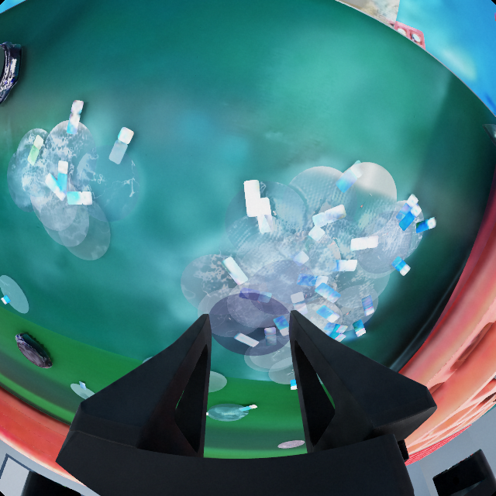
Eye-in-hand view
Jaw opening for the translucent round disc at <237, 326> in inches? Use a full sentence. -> The translucent round disc at <237, 326> measures 1.5 inches across.
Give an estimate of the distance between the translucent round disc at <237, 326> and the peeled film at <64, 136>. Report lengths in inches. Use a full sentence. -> A string stretched from the translucent round disc at <237, 326> to the peeled film at <64, 136> would measure 5.6 inches.
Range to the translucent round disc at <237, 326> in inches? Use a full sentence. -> The translucent round disc at <237, 326> has a depth from the camera of 4.3 inches.
